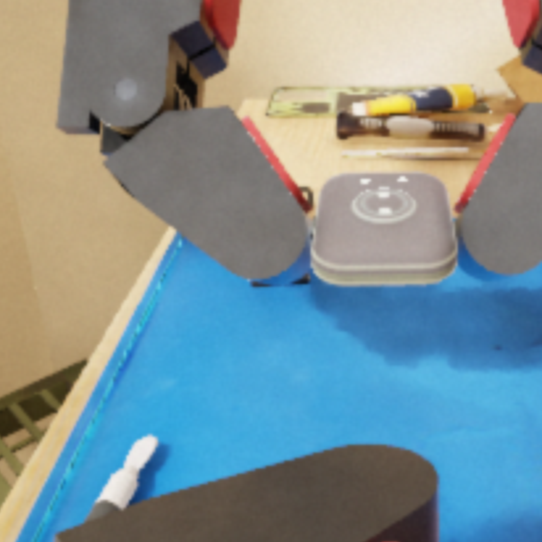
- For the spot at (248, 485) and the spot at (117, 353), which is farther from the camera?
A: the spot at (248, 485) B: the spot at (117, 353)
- B
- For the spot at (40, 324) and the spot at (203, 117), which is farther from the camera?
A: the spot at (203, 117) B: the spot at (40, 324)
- B
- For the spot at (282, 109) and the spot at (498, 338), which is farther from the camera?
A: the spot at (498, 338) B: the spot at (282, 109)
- B
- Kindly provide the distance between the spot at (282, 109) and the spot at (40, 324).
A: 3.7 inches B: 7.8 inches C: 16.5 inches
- C
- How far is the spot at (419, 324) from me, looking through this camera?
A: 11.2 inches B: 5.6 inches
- A
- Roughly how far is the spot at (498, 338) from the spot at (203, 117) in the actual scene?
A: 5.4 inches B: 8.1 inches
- A
